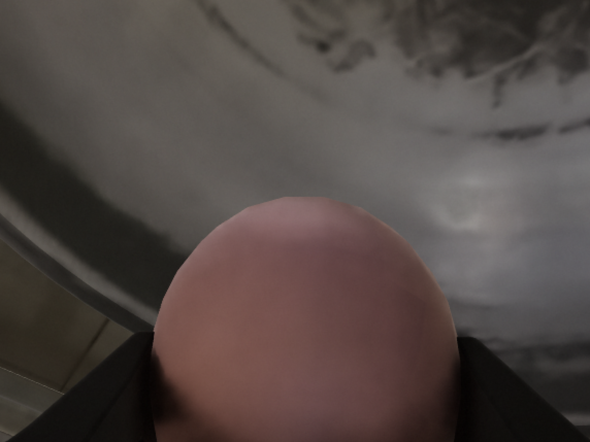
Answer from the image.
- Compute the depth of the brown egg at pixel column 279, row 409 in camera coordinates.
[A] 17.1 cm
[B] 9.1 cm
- B
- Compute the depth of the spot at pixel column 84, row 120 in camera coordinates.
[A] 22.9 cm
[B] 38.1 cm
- A
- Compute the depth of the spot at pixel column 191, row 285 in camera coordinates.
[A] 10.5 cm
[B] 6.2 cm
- A
